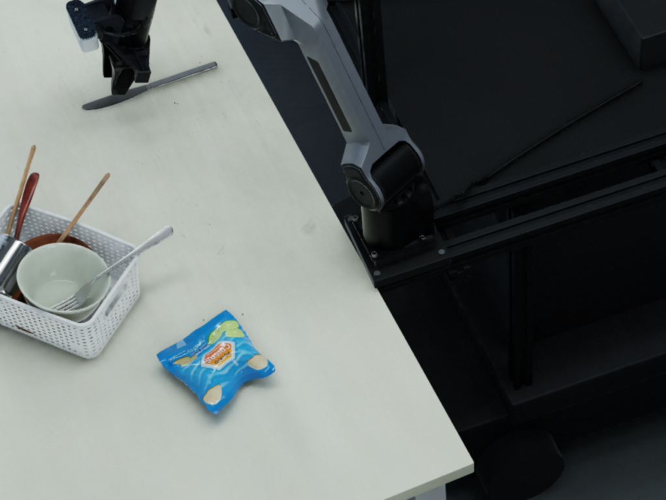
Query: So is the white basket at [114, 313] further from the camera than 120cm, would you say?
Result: Yes
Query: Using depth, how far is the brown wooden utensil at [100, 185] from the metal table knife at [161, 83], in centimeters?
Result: 33
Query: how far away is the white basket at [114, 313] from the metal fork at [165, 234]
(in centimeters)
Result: 13
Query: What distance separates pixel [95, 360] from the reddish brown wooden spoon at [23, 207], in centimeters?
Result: 24
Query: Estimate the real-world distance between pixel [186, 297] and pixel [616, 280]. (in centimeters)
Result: 81
